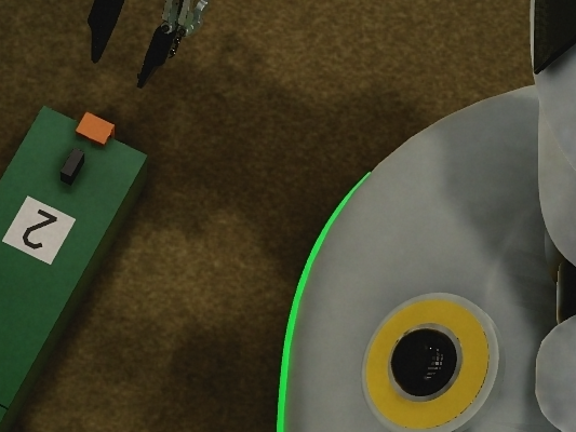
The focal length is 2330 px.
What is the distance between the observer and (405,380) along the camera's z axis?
59.33 inches

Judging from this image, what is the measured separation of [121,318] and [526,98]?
0.352m

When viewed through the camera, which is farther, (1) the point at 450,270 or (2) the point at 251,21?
(2) the point at 251,21

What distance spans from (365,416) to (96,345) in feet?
0.934

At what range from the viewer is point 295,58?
183.7 cm

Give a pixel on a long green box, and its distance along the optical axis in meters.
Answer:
(72,172), 1.709 meters

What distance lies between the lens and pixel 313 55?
1.840 m

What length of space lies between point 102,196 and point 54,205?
3.6cm

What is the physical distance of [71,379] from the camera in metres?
1.729

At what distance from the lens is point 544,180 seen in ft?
4.145

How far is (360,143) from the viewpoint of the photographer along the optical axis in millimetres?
1816

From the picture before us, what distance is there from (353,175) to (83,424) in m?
0.288

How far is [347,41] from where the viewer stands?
184.6cm

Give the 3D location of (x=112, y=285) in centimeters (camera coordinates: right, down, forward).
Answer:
(-13.2, 5.3, 175.8)

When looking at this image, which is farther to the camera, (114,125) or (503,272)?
(114,125)

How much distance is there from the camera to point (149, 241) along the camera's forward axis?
1.773m

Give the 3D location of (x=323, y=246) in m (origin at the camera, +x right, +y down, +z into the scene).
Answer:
(0.025, 0.022, 1.632)
